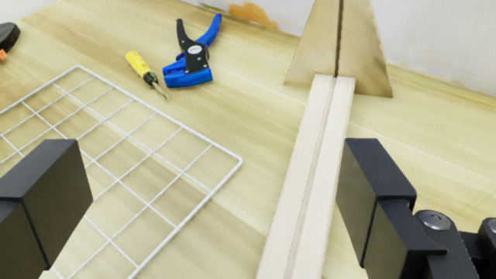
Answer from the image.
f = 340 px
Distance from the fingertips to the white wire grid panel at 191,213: 267 mm.
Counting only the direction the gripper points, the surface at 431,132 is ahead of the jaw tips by 265 mm.
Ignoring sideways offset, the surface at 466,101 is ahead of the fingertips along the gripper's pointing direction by 302 mm.
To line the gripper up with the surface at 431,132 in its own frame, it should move 207 mm right and 127 mm down.
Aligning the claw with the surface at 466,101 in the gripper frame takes 261 mm right and 107 mm down.
